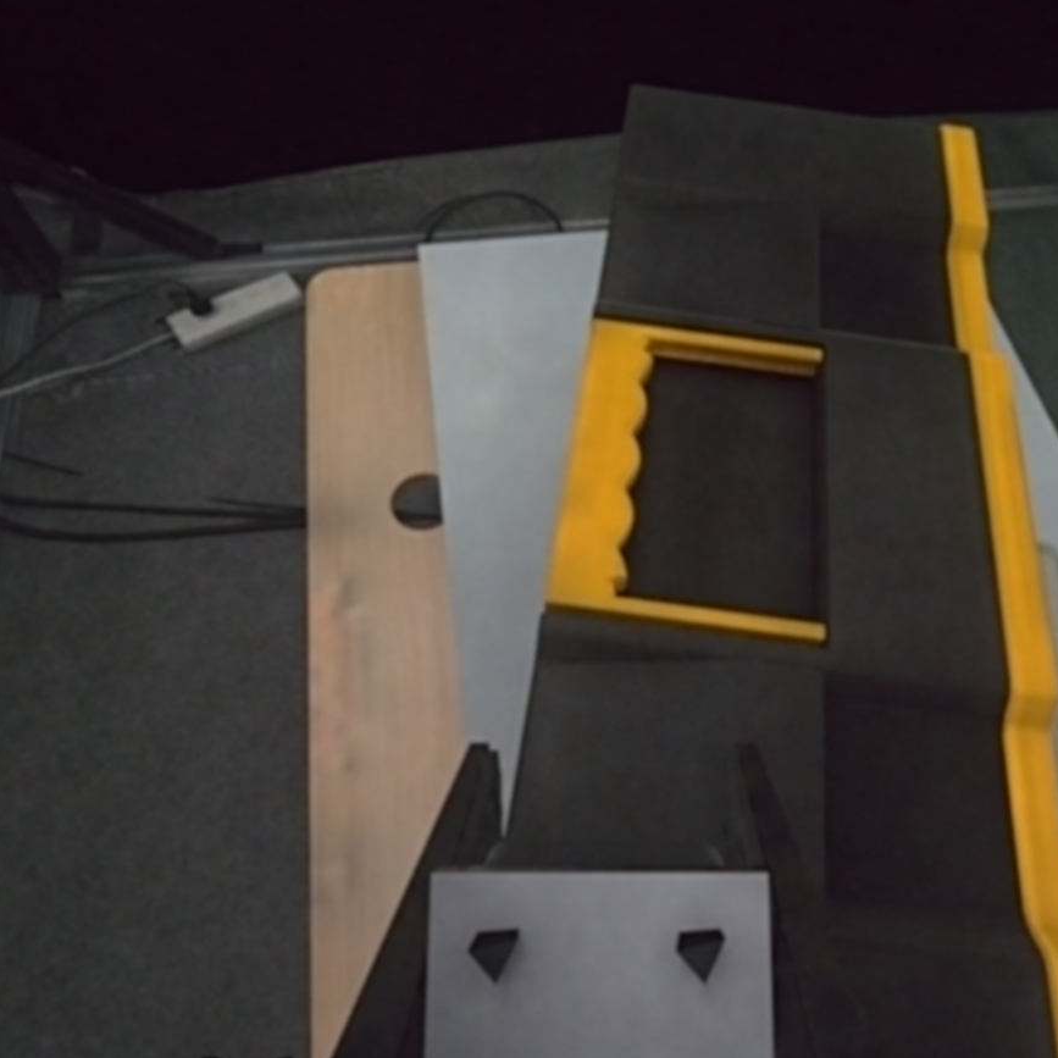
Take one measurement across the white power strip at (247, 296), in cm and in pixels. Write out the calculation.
Real size ~ 21.5 cm
Opposite edges: (172, 328), (290, 279)
Apparent size = sqrt((290 - 172)**2 + (328 - 279)**2) = 128 px
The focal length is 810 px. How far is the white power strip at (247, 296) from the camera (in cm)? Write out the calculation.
Distance from the camera = focal length * real size / apparent size = 810 * 21.5 / 128 = 136.1 cm
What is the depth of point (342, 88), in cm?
147.7
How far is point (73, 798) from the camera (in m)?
1.057
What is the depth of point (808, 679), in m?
0.228
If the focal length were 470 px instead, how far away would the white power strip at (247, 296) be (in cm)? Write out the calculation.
Distance from the camera = focal length * real size / apparent size = 470 * 21.5 / 128 = 78.9 cm
